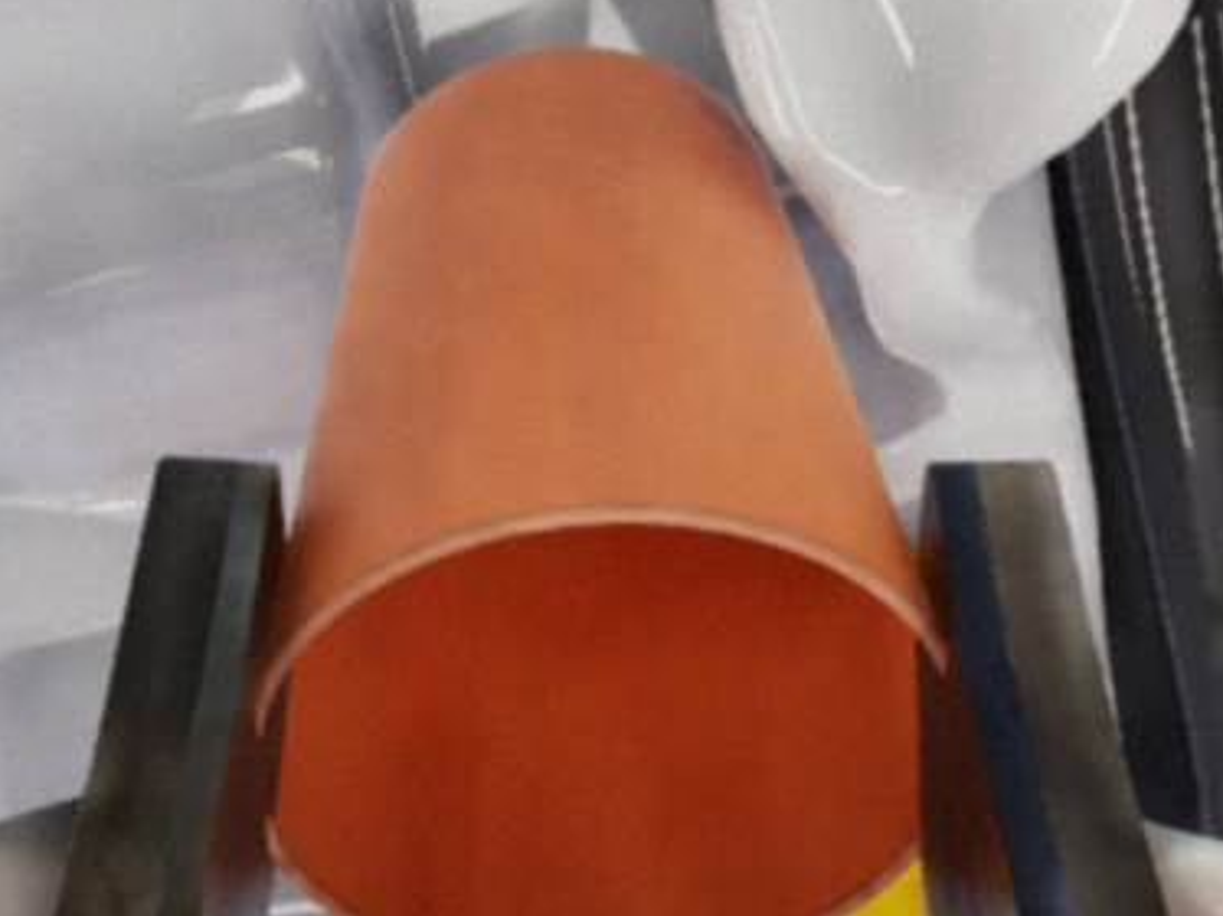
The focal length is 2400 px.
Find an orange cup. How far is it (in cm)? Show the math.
Position in the image: (554, 456)
Endpoints: (301, 480), (915, 562)
Span in the image = √((915 - 301)² + (562 - 480)²) = 619 px
True span ≈ 3.5 cm
Depth = focal length · true span / span in the image = 2400 · 3.5 / 619 = 13.6 cm
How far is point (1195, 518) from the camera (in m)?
0.211
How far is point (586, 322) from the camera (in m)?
0.136
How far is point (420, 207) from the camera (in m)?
0.153
